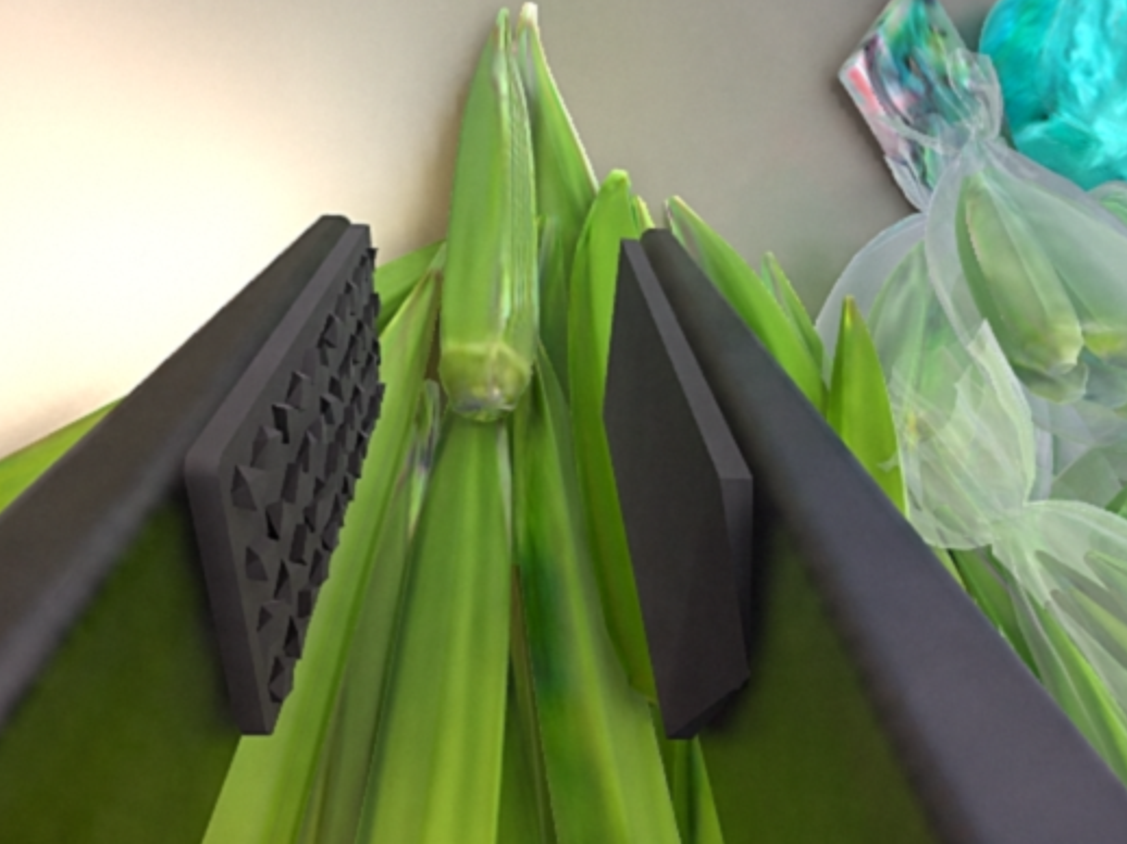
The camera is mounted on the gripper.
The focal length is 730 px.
- the okra pod near (497, 281) width estimate (m): 0.023
